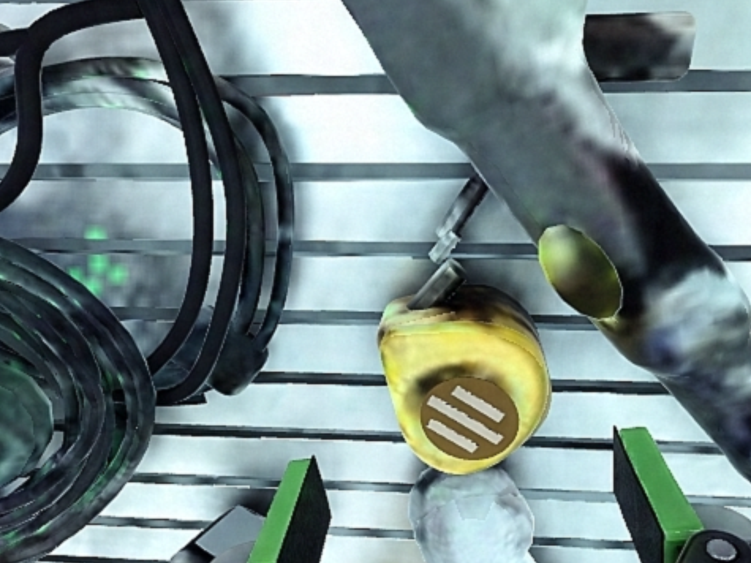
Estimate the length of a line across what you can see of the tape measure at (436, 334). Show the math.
True size: about 5.8 cm
Edges: (379, 354), (521, 306)
Size in pixels = sqrt((521 - 379)^2 + (354 - 306)^2) = 150 px
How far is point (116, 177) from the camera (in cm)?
21.5
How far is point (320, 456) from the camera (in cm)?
26.0
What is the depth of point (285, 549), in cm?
12.1
